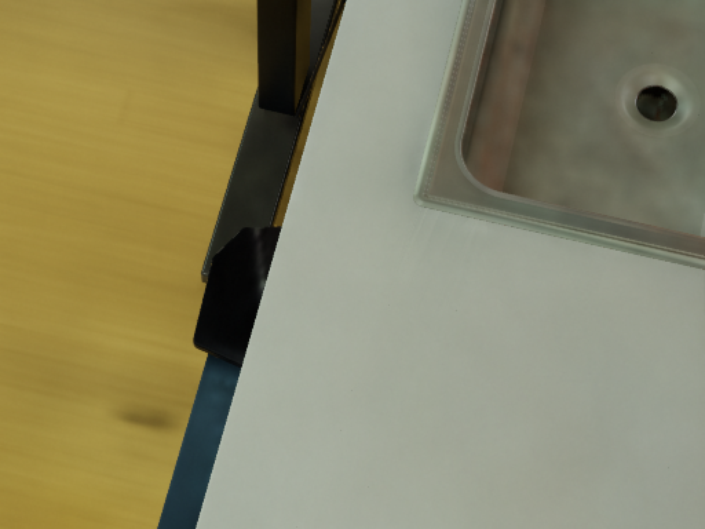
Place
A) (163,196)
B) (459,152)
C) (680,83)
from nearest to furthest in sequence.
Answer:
(459,152), (680,83), (163,196)

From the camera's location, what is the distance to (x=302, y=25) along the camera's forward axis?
276.2cm

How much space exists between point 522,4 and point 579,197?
0.232 meters

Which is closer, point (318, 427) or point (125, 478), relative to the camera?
point (318, 427)

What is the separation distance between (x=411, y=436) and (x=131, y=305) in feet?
3.457

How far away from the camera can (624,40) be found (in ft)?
7.292

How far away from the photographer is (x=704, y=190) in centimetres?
214.7

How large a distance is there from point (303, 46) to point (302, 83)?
0.094m

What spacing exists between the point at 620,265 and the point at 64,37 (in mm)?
1321

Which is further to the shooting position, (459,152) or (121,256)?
(121,256)

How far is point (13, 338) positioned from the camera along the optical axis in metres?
2.861

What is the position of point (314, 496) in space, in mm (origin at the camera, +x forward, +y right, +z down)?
(1874, -34, 208)

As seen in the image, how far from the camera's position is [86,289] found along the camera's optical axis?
2.895 metres

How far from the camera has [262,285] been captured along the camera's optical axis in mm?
2000

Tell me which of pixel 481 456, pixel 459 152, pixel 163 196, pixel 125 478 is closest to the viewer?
pixel 481 456

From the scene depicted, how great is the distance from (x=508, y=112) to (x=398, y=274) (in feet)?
0.958

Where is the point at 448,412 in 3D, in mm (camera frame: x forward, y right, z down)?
(1913, 88, 135)

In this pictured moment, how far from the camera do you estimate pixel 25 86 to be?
3.030 metres

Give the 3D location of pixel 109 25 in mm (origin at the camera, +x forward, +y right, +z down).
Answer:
(3079, -358, -352)

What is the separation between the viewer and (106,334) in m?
2.868

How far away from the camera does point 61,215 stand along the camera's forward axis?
2943mm

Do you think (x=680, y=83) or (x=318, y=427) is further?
(x=680, y=83)

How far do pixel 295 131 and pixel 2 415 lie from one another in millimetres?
559
